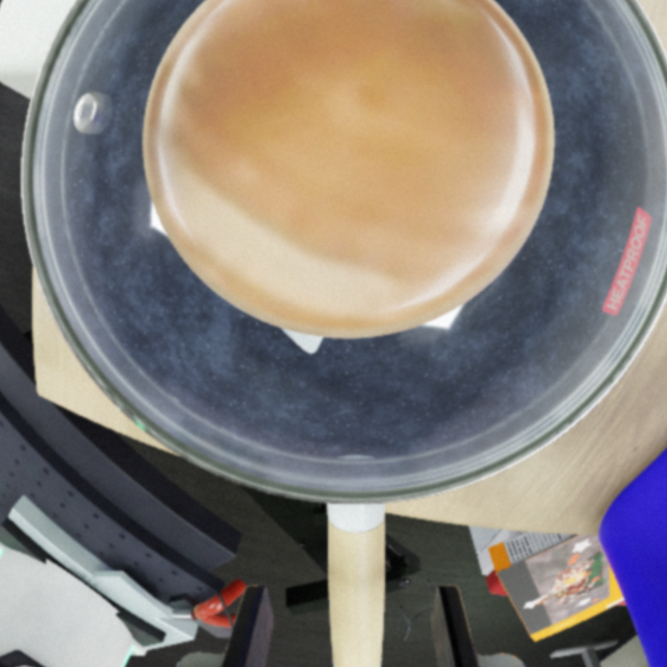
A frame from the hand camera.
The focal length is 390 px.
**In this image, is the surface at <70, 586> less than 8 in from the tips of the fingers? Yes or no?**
no

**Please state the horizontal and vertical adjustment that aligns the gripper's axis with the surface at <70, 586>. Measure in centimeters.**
22.8 cm to the left and 13.8 cm down

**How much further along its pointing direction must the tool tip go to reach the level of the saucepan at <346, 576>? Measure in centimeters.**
1.3 cm

